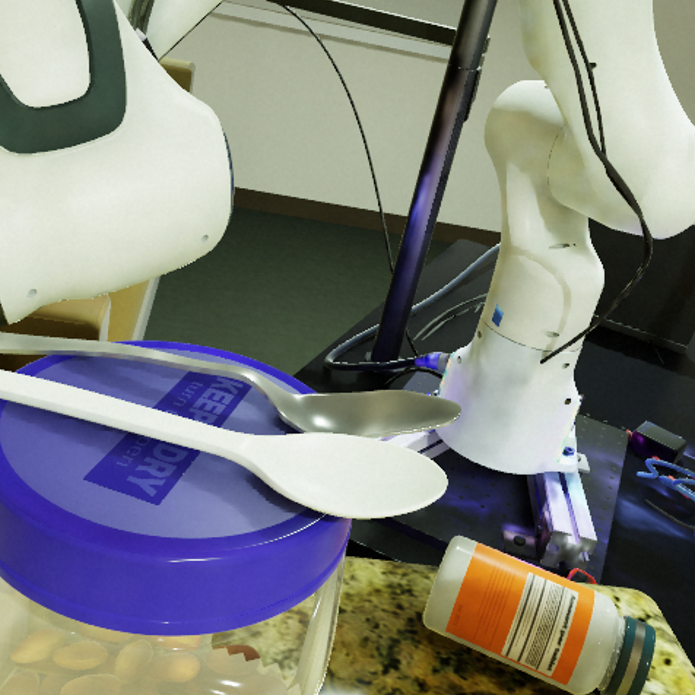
Prompt: Give an estimate of the distance between the metal spoon at (x=335, y=409) and the spot at pixel (x=495, y=634). Give it in centimeters. Just the number.
Response: 19.9

Prompt: Give an estimate of the distance between the power brick at (x=660, y=444) and the white spoon at (x=352, y=469). Give it in centimeters. Just the number.
Response: 98.7

Prompt: Give an estimate of the distance between the spot at pixel (x=409, y=497) and the spot at pixel (x=573, y=289). Give it in centimeters. Just the number.
Response: 64.1

Prompt: Give an estimate of the distance between the spot at pixel (x=118, y=202) and the spot at pixel (x=27, y=497). Give it in centimeters. Just the number.
Response: 21.1

Prompt: Give an estimate of the distance between the spot at pixel (x=130, y=469) and the spot at pixel (x=62, y=267). Give it in centimeters. Just the number.
Response: 19.5

Prompt: What's the depth of the white spoon at (x=352, y=469) in this frame? Give it in centimeters. Just the number.
Response: 23.4

Prompt: Distance from camera: which is greater, the power brick at (x=660, y=444) or the spot at pixel (x=62, y=267)?
Response: power brick at (x=660, y=444)

Prompt: How far back is the metal spoon at (x=335, y=409) relative to the spot at pixel (x=409, y=497), as seen by the camera? Give it in centimeters. Just the number.
Response: 4.4

